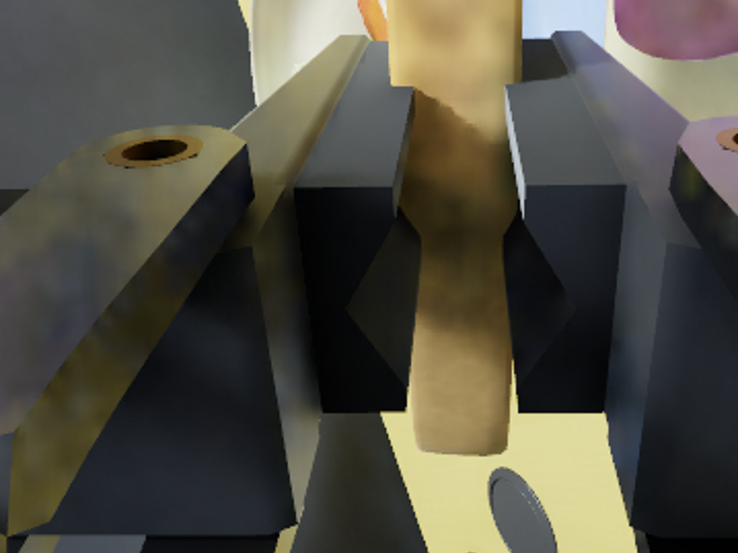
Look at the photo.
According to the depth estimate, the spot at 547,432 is 325 mm from the camera.
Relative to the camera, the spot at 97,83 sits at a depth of 586 mm.
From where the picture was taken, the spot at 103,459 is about 55 mm away.
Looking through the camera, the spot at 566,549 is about 337 mm away.
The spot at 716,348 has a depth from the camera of 45 mm.
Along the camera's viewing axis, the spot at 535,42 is 98 mm out.
